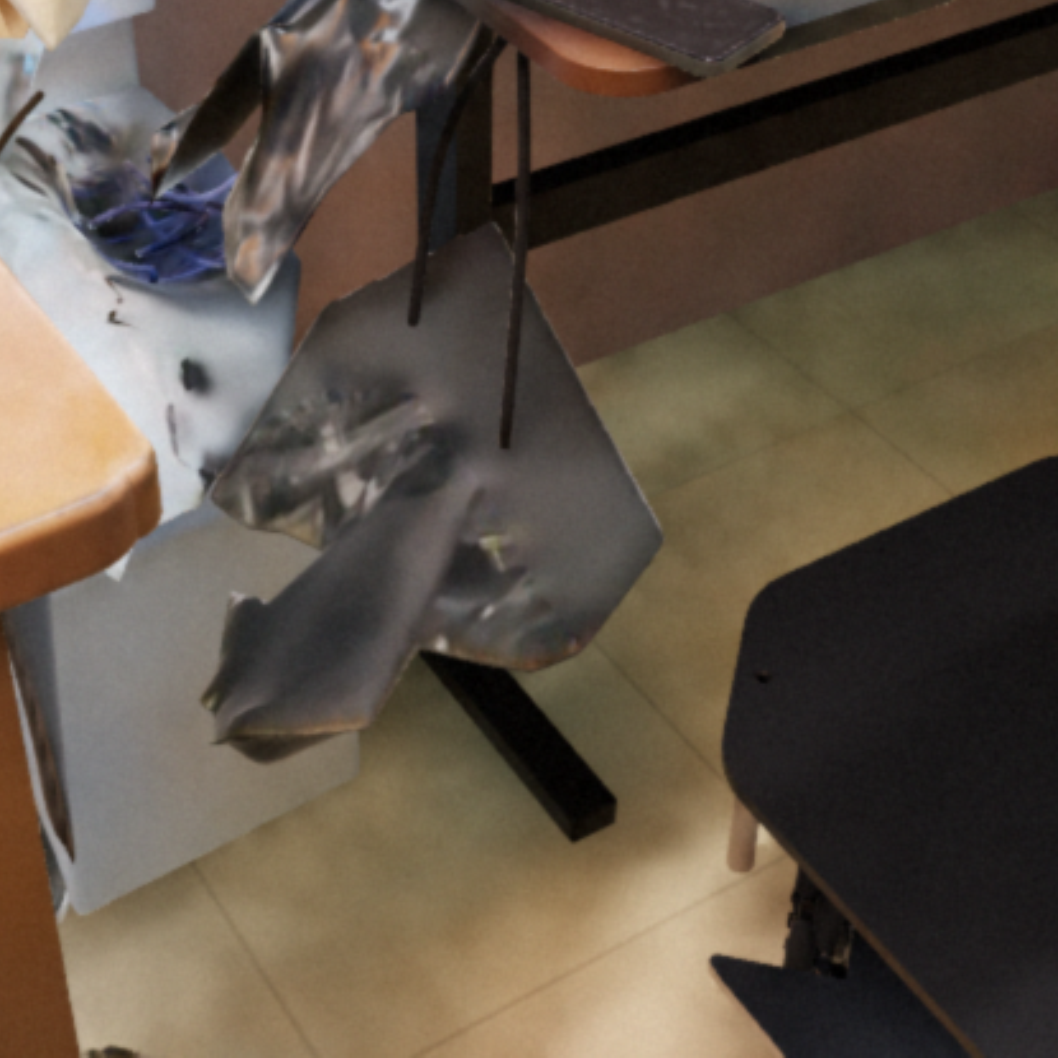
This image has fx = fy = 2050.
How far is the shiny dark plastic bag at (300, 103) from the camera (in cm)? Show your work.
Actual span ≈ 10.1 cm
Edges: (240, 48), (359, 157)
Apparent span = √((359 − 240)² + (157 − 48)²) = 161 px
Distance = focal length × actual span ÷ apparent span = 2050 × 10.1 ÷ 161 = 128.6 cm
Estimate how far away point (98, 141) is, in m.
1.560
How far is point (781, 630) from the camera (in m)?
1.390
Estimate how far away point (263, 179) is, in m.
1.263
